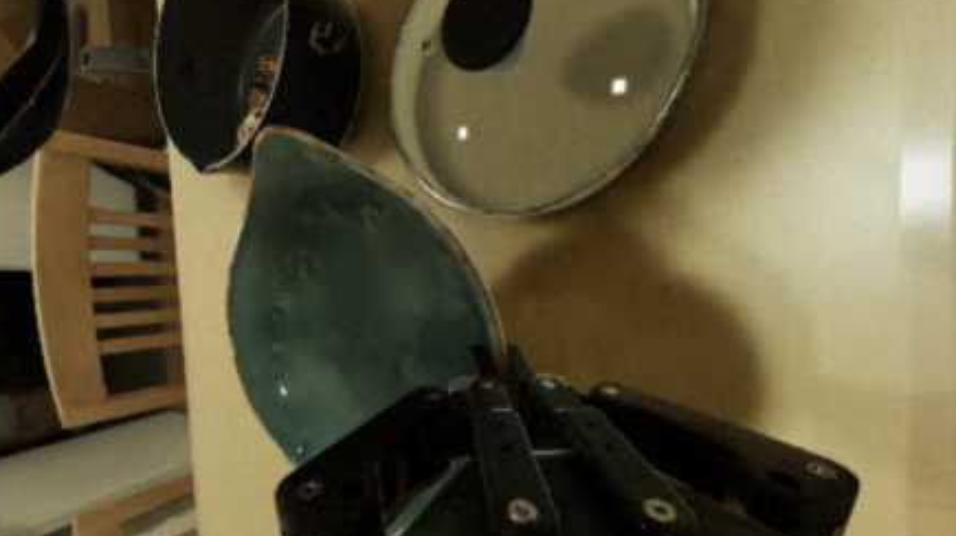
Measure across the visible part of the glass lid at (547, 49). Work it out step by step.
Real size ≈ 19.8 cm
Edges: (395, 49), (698, 49)
Size in the image = 698 − 395 = 303 px
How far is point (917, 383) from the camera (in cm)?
18.3
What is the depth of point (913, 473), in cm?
18.6
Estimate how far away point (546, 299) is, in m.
0.275
